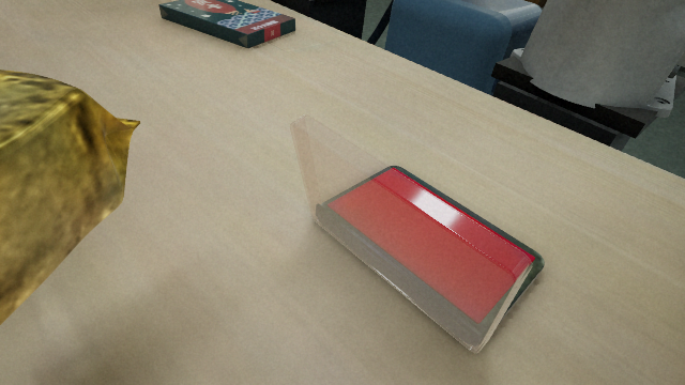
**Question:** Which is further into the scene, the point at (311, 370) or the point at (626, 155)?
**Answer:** point at (626, 155)

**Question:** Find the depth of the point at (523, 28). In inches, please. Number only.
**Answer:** 25.1

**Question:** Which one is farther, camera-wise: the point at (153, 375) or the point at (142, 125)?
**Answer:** point at (142, 125)

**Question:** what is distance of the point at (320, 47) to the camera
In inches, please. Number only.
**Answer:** 19.6

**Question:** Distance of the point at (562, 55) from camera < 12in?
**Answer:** no

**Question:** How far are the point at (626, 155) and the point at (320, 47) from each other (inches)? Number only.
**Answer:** 14.0

